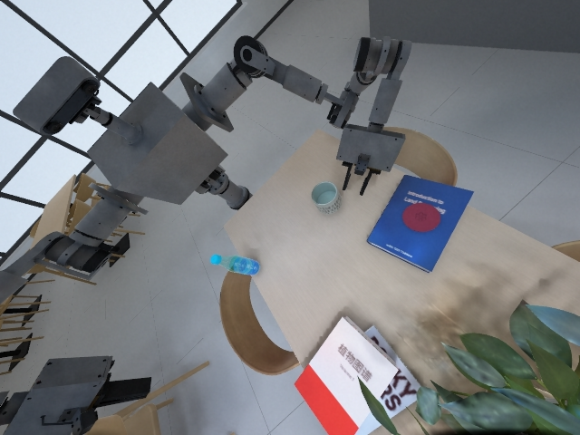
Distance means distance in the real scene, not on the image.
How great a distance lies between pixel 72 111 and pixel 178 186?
31.1 cm

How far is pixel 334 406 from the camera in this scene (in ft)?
1.353

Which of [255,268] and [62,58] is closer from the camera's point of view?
[62,58]

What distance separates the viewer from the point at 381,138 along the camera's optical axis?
16.70 inches

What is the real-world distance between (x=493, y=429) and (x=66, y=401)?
61.1 centimetres

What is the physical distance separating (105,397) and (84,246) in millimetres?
438

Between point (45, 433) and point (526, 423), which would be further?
point (45, 433)

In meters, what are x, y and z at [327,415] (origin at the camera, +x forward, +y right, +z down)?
(0.412, 0.086, 0.454)

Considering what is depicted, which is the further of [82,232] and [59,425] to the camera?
[82,232]

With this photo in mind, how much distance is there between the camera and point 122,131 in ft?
1.560

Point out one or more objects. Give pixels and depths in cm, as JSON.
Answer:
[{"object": "blue book", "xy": [395, 234], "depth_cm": 53.2}, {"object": "water bottle", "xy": [232, 262], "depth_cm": 60.2}, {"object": "chair", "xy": [240, 323], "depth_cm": 76.8}, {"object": "dark red round coaster", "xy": [429, 218], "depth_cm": 50.6}, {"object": "potted plant", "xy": [537, 330], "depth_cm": 27.0}]

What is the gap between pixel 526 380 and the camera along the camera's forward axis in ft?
0.861

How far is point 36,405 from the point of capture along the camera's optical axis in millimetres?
272

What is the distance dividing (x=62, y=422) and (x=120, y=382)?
75 millimetres

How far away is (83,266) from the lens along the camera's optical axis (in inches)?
21.27

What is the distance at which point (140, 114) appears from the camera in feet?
1.704

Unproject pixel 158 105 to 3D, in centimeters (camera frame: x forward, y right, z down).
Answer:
(51.2, -37.6, -32.0)

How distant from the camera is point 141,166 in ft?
1.678
